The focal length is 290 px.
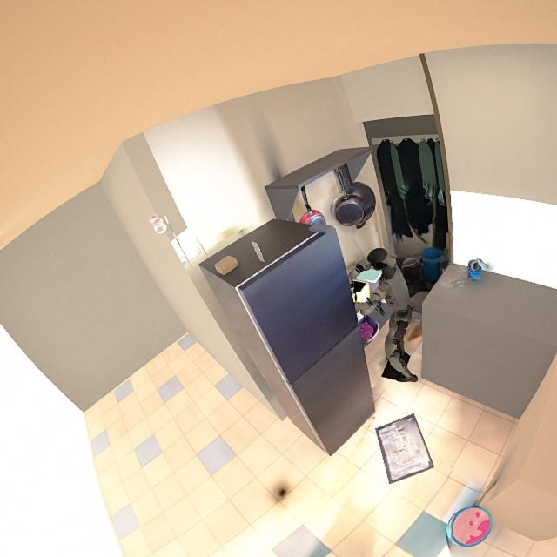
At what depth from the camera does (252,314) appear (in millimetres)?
1137

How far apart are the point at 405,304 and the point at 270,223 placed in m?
1.06

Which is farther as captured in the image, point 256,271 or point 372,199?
point 372,199

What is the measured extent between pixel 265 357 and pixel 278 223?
0.73 meters

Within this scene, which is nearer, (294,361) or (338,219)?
(294,361)

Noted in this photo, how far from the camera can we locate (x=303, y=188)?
167.6cm

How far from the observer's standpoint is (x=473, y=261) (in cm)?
172.8

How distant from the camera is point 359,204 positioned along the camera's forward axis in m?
1.89

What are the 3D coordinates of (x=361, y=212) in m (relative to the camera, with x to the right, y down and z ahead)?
(0.592, -0.468, 1.941)

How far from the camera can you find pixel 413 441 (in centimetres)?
175.2

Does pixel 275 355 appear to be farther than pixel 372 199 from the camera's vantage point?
No

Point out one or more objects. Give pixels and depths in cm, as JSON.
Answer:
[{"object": "floor mat", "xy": [406, 432], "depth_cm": 184.5}, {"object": "blue plastic container", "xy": [432, 260], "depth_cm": 302.2}, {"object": "frying pan", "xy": [349, 214], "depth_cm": 196.5}]

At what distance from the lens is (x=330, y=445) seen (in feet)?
5.91

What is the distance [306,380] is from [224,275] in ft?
2.27

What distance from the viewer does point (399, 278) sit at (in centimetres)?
180.0

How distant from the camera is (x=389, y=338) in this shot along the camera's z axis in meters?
1.95

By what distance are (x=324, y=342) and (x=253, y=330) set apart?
38.0cm

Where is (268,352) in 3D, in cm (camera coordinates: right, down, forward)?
(-4.7, 35.2, 132.1)
